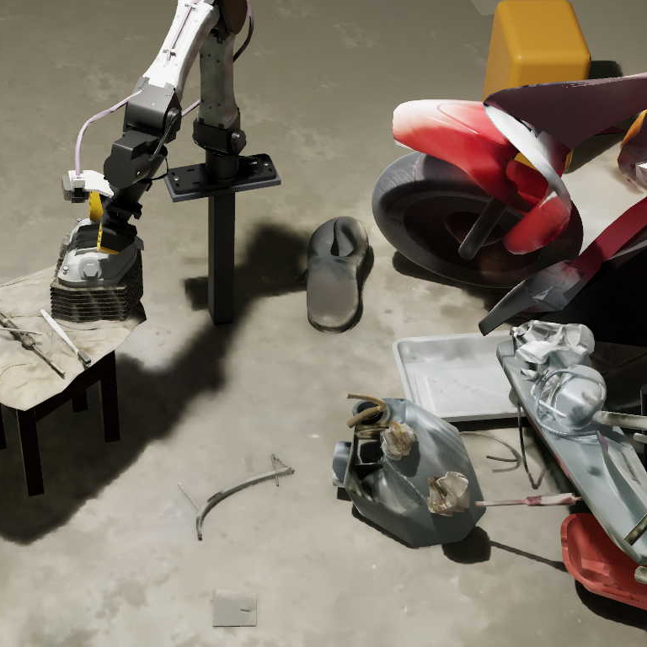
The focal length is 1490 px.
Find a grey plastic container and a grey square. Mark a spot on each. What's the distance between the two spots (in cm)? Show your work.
Grey plastic container: pixel (430, 476), depth: about 260.3 cm
Grey square: pixel (227, 602), depth: about 255.0 cm
Offset across the image: about 41.0 cm
Depth offset = 260.3 - 255.0 = 5.3 cm
Distance = sqrt(offset across the image^2 + depth offset^2) = sqrt(41.0^2 + 5.3^2) = 41.3 cm
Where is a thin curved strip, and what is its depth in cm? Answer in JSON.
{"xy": [253, 478], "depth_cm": 274.2}
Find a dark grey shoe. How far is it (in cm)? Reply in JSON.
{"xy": [337, 258], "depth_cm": 308.3}
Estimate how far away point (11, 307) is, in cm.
259.9
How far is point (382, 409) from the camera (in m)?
2.595
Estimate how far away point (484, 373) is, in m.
2.968
